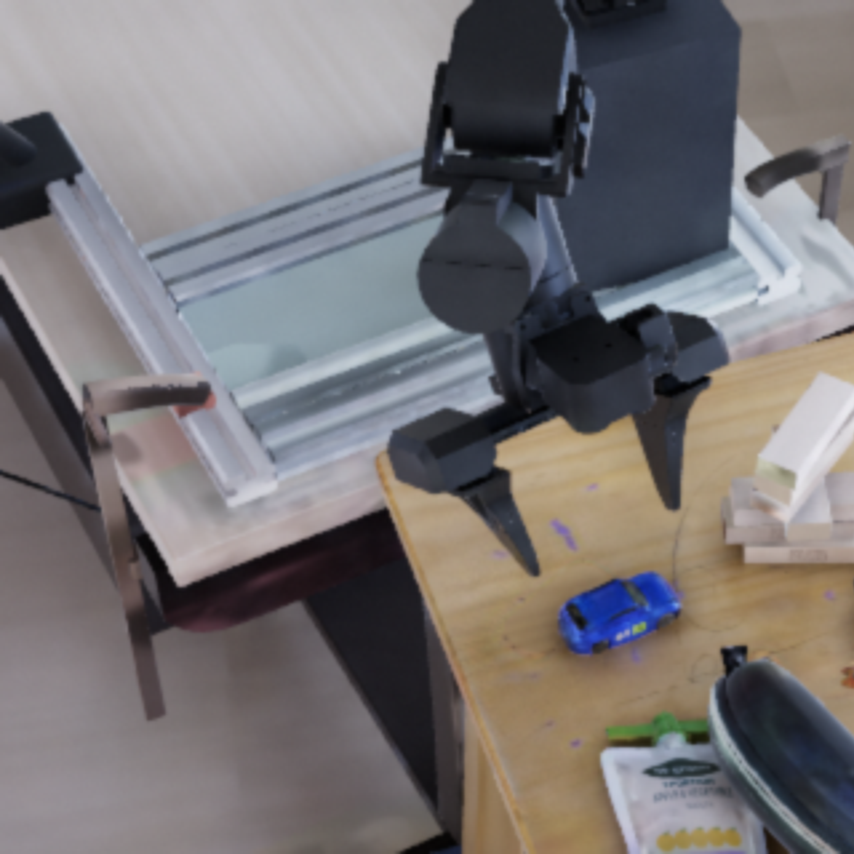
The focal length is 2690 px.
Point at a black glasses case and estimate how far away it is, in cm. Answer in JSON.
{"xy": [785, 745], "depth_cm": 137.4}
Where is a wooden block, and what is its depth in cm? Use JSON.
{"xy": [761, 551], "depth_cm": 153.7}
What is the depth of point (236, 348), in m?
1.967
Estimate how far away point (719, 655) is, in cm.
149.9
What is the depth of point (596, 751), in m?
1.452
